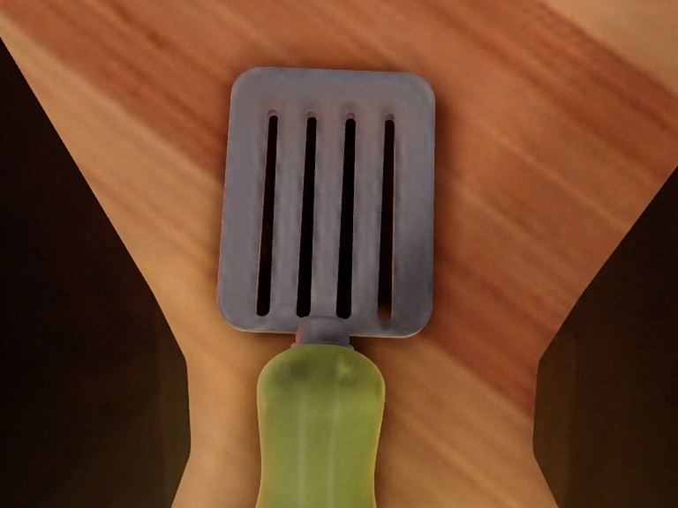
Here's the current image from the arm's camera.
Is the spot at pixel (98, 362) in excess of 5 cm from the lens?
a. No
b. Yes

b. Yes

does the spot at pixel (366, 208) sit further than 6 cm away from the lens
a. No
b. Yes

b. Yes

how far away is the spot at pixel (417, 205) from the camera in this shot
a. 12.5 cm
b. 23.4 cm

a. 12.5 cm

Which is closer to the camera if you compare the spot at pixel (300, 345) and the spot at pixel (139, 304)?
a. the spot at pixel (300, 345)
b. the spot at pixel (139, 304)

b. the spot at pixel (139, 304)

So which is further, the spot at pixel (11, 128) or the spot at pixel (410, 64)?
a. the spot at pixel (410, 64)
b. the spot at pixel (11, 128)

a. the spot at pixel (410, 64)

